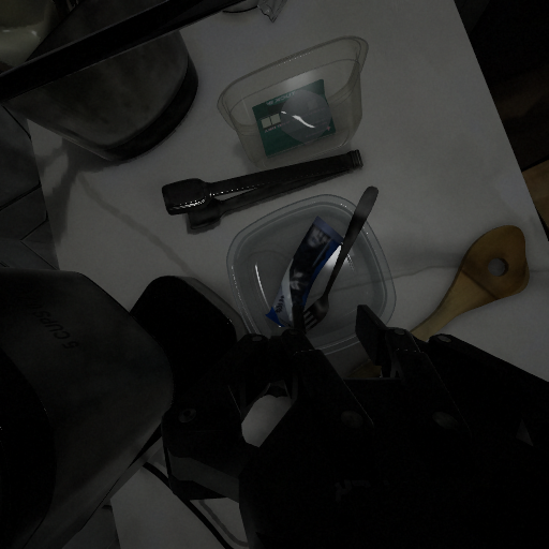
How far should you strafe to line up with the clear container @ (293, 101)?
left 22 mm
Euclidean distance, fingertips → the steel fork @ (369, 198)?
144 mm
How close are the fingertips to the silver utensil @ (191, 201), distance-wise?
200 mm
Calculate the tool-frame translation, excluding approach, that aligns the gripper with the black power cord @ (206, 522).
left 123 mm and down 309 mm
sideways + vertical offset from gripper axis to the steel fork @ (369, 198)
right 56 mm and up 81 mm
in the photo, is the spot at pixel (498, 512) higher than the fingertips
no
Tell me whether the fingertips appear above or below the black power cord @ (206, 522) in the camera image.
above
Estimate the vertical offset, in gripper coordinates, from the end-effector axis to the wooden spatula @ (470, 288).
down 16 mm
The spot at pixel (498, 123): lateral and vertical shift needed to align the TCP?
right 217 mm and up 165 mm
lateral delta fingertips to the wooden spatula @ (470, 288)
right 180 mm
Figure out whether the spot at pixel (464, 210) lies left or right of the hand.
right
